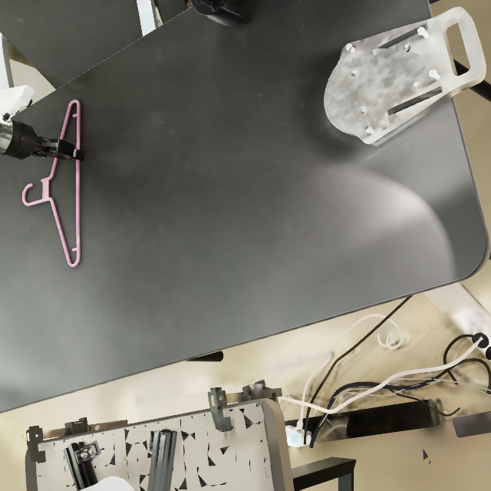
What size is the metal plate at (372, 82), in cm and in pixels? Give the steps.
Actual size ≈ 28.6 cm
Edge pixels: (327, 116), (474, 25)
Size in pixels = √((474 − 327)² + (116 − 25)²) = 173 px
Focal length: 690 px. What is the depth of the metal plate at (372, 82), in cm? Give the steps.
Depth = focal length × actual size / size in pixels = 690 × 28.6 / 173 = 114.1 cm
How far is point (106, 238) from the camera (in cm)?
148.7
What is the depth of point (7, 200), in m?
1.69
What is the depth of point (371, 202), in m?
1.16
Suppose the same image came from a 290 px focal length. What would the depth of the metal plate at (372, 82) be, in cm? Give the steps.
Depth = focal length × actual size / size in pixels = 290 × 28.6 / 173 = 47.9 cm
